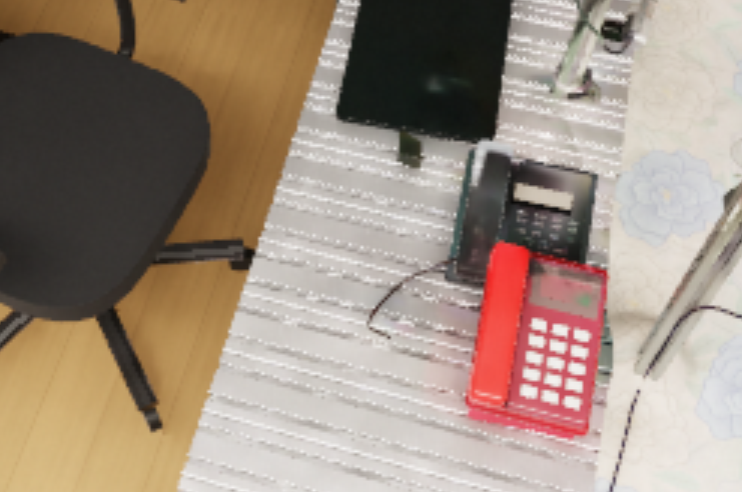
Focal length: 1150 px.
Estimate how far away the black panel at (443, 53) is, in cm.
162.5
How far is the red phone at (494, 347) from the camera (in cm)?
135.8
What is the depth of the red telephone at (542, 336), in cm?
136.1
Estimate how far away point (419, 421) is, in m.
1.375
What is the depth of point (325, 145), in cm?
157.5
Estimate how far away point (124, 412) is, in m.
2.156
